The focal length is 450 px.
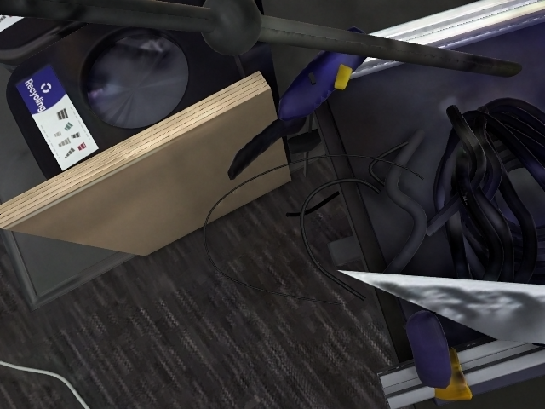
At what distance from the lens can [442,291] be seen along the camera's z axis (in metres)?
0.316

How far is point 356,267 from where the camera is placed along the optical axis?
1.216 metres

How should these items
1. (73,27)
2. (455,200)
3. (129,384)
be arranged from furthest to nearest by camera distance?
(129,384) > (73,27) > (455,200)

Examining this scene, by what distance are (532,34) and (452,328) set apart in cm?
26.9

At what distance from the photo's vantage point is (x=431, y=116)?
39.2cm

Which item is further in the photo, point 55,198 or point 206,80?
point 206,80

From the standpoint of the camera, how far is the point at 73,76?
2.694ft

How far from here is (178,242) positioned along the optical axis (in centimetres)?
127.6

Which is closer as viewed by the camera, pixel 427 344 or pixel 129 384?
pixel 427 344

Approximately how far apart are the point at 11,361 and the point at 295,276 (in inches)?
32.96

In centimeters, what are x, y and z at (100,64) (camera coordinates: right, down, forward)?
(-33.1, -27.1, 86.0)

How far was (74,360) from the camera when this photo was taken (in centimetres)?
124.2

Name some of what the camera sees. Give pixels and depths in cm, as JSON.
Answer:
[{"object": "pointed silver-grey sheet", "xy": [515, 306], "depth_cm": 30.9}]

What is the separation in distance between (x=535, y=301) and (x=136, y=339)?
3.693 feet

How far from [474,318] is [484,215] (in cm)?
7.7

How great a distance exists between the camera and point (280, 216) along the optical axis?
4.138 ft

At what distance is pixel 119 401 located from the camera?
47.62 inches

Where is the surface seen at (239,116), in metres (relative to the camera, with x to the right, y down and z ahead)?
(-0.054, -0.144, 0.729)
